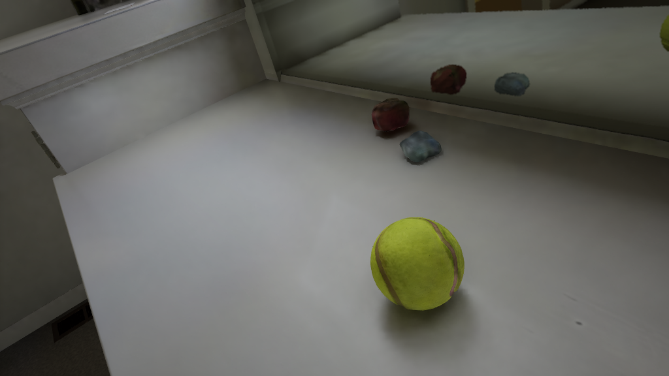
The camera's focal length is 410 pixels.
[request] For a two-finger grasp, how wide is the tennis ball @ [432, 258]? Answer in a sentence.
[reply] The true width of the tennis ball @ [432, 258] is 61 mm.
